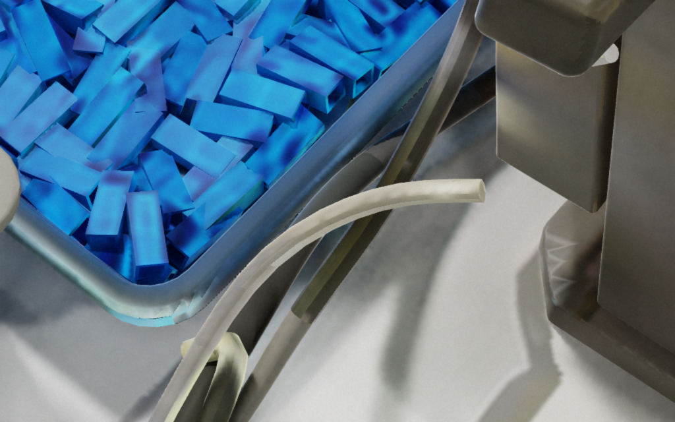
Q: What's the depth of the blue tray at 215,277 in this frame? Tell me briefly.
A: The camera is 54.8cm from the blue tray at 215,277.
Q: What's the depth of point 557,92 in this frame? Tell me briefly.
A: The camera is 50.3cm from point 557,92.
Q: What's the depth of point 375,8 in this frame? Tell me briefly.
A: The camera is 61.7cm from point 375,8.
Q: What's the depth of the blue connector shell at 202,81 in this frame? Tell me briefly.
A: The camera is 60.3cm from the blue connector shell at 202,81.
Q: What's the depth of point 205,54 in this frame? Tell me briefly.
A: The camera is 60.8cm from point 205,54.
